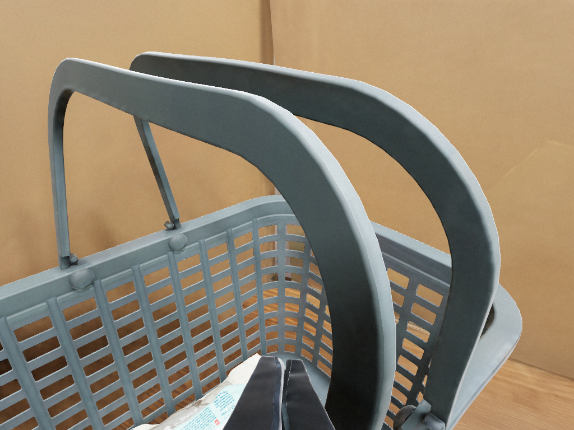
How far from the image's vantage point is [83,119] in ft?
1.134

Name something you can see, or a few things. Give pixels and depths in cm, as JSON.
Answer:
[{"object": "grey plastic basket", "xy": [205, 110], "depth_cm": 12.2}]

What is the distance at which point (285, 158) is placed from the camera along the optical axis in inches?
3.85

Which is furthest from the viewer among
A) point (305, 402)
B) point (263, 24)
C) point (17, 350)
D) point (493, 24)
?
point (263, 24)

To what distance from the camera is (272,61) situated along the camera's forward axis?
57.3cm

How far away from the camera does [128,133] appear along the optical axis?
1.278 feet

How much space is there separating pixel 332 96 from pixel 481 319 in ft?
0.340

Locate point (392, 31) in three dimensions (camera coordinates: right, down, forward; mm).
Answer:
(130, -227, 454)

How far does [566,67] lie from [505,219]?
0.192 metres

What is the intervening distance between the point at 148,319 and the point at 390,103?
0.338 metres

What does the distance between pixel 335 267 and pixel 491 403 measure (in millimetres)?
553

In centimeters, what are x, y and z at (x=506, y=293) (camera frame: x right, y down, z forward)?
(17.6, 6.3, 29.4)

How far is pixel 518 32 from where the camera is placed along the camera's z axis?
0.401 m

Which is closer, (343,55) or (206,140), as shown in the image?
(206,140)

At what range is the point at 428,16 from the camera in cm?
43.1

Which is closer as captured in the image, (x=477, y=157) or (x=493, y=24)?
(x=493, y=24)

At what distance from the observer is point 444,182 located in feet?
0.408

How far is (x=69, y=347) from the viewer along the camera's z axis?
12.89 inches
